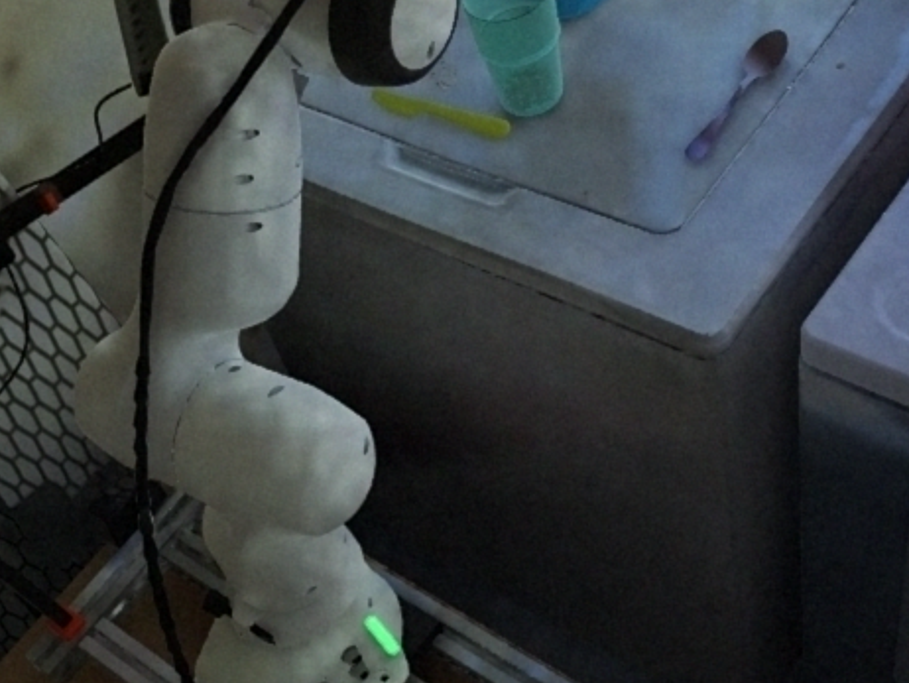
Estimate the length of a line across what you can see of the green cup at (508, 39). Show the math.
Physical size ~ 8.1 cm
Opposite edges: (476, 49), (558, 24)
Size in the image = sqrt((558 - 476)**2 + (49 - 24)**2) = 86 px
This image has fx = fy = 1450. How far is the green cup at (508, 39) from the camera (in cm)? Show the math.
Distance = focal length * physical size / size in the image = 1450 * 8.1 / 86 = 136.6 cm
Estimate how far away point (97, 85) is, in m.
1.615
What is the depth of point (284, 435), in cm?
101.4
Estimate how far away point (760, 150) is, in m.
1.370
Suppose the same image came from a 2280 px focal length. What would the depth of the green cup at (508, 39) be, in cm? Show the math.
Distance = focal length * physical size / size in the image = 2280 * 8.1 / 86 = 214.7 cm
